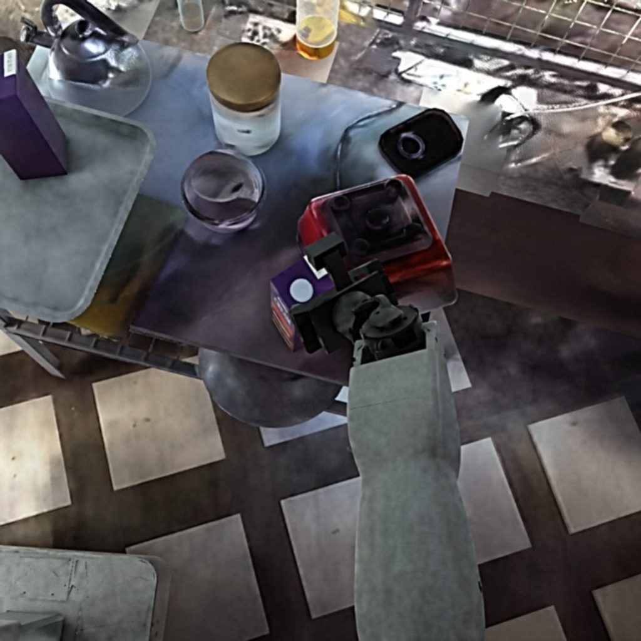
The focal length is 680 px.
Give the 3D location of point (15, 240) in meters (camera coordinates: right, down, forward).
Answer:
(-0.467, -0.123, 1.039)

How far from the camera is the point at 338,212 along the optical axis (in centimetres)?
104.0

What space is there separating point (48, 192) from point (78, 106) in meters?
0.153

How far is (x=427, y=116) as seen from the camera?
4.323 ft

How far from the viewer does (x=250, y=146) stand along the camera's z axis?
1.241 meters

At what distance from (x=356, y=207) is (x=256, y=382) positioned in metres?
0.434

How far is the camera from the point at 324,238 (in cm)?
80.5

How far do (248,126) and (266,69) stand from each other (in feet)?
0.330

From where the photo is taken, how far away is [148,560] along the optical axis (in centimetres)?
149.4

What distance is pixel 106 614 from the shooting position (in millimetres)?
1454

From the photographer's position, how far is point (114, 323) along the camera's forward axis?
1153 mm

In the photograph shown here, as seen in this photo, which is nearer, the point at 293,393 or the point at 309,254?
the point at 309,254

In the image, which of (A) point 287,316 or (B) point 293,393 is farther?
(B) point 293,393

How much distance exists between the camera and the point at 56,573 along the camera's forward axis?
1475mm

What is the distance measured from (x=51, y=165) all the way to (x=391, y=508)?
0.780 m

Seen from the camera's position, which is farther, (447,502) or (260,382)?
(260,382)

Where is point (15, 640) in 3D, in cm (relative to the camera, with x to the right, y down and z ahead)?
(-51.1, 53.5, 113.3)
